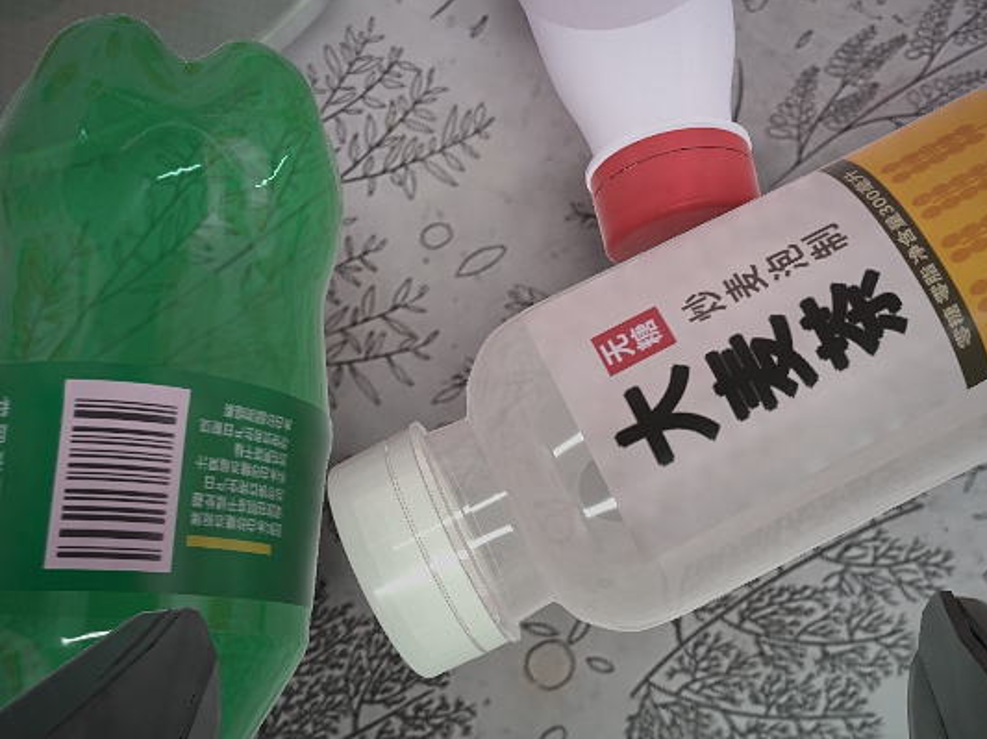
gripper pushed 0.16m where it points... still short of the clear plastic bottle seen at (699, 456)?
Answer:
no
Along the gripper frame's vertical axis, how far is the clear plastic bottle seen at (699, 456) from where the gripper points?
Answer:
down: 0.024m
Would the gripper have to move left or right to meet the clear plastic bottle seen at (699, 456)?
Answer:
right
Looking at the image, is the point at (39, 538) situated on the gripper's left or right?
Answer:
left
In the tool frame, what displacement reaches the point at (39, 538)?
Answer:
left: 0.077m, down: 0.033m, forward: 0.060m
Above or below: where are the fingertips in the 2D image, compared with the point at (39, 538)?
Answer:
below
